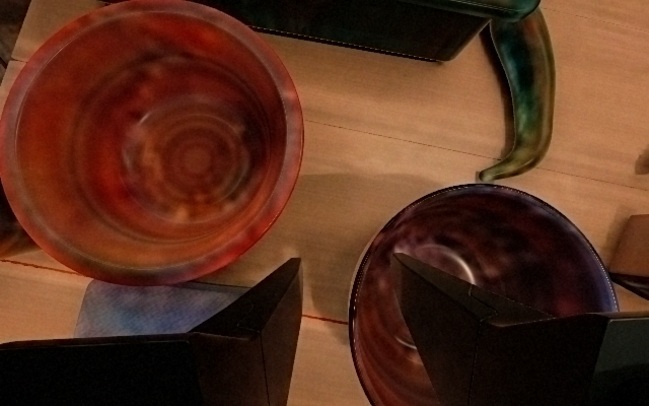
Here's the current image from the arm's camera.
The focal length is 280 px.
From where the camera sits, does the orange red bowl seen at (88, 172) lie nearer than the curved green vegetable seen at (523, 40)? yes
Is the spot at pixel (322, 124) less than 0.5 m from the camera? yes
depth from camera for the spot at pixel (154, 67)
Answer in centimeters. 18.5 cm
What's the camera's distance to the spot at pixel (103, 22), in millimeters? 158 mm
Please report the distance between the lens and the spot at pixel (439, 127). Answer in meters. 0.230 m
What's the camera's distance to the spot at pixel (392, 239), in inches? 7.8 in
